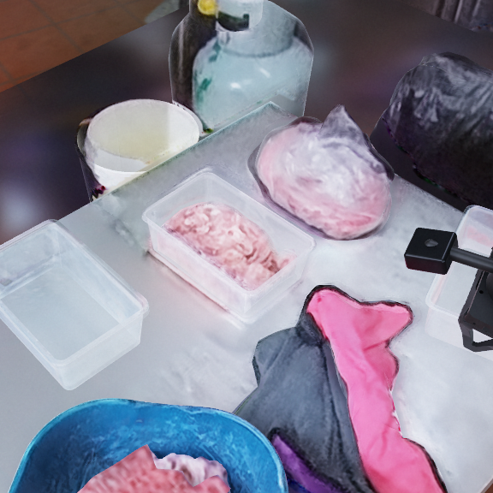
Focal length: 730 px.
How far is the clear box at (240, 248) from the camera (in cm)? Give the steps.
Real size ~ 19.4 cm
Edges: (168, 194), (289, 286)
Size in pixels = sqrt((289 - 168)**2 + (286 - 194)**2) = 152 px
Distance = focal length * real size / size in pixels = 730 * 19.4 / 152 = 93.2 cm
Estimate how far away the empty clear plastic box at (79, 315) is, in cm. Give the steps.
Real size ~ 19.5 cm
Edges: (10, 239), (118, 358)
Size in pixels = sqrt((118 - 10)**2 + (358 - 239)**2) = 161 px
Distance = focal length * real size / size in pixels = 730 * 19.5 / 161 = 88.4 cm
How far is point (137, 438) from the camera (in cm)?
70.7
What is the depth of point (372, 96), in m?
2.537
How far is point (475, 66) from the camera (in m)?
1.323
